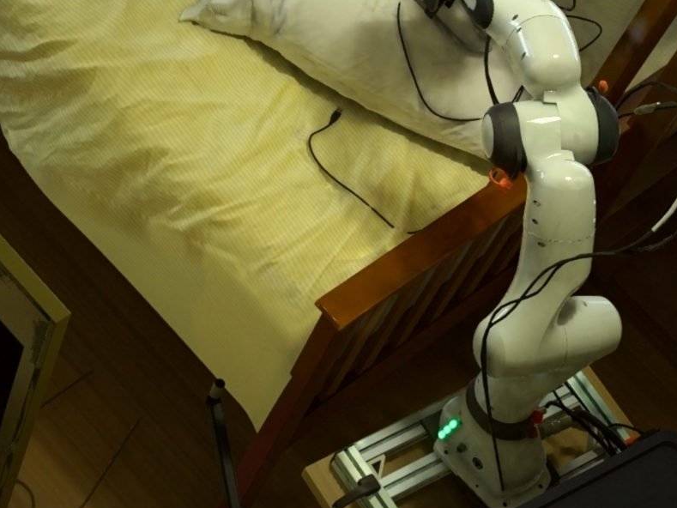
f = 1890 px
Work out how far the surface at x=316, y=101 is from the camera's viewpoint. (in centimeters)
=> 353
The surface at x=221, y=504 is how far from the camera in centimeters?
=> 383
How far back from the lens is the surface at x=302, y=468 in centimeters?
=> 402
Which is further off, the surface at x=622, y=214 or the surface at x=599, y=98?
=> surface at x=622, y=214
Along the viewing direction, how far away is the surface at x=365, y=68 in centimeters?
=> 346
Give me the range from the camera to the surface at x=112, y=249. (in centimeters)
=> 359
Estimate the real-world distance between the surface at x=599, y=98 and the surface at x=302, y=468. (in centimeters)
=> 138
